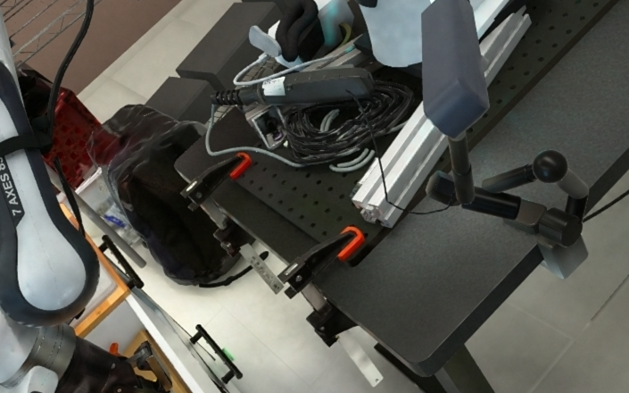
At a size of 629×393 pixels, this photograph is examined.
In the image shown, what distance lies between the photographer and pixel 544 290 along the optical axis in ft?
5.14

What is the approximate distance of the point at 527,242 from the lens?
76.6 cm

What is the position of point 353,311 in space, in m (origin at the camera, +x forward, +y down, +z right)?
(0.813, 0.123, 0.042)

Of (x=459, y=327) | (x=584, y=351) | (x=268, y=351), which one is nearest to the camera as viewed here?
(x=459, y=327)

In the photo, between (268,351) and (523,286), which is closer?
(523,286)

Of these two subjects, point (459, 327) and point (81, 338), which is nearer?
point (459, 327)

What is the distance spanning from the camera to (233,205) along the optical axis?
1037 millimetres

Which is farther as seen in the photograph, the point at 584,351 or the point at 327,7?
the point at 584,351

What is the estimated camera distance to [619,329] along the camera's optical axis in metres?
1.44

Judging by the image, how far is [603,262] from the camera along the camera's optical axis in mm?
1548

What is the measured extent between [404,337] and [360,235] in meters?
0.14

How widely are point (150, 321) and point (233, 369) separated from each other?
0.43 meters

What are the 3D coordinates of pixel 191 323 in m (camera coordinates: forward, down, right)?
(1.994, 0.337, -0.326)

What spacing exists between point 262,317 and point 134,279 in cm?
58.6

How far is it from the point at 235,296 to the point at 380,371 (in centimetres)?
51.4

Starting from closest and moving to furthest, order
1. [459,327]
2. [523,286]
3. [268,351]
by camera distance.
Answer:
1. [459,327]
2. [523,286]
3. [268,351]

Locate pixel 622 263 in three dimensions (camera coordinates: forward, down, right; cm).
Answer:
(152.7, 13.2, 61.0)

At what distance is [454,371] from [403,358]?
1.690 ft

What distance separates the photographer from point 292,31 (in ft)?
3.63

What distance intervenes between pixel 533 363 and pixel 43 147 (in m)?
1.09

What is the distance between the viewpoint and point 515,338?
1527 millimetres

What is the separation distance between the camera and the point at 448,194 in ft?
2.19

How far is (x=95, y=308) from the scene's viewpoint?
1258 millimetres
